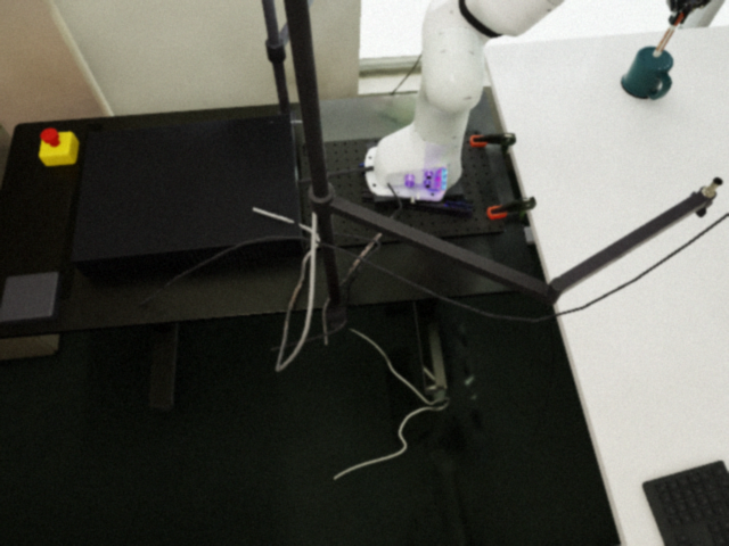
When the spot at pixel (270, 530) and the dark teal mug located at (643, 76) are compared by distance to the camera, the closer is the dark teal mug located at (643, 76).
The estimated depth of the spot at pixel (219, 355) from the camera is 2.07 m.
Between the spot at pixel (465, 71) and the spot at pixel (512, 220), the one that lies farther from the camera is the spot at pixel (512, 220).
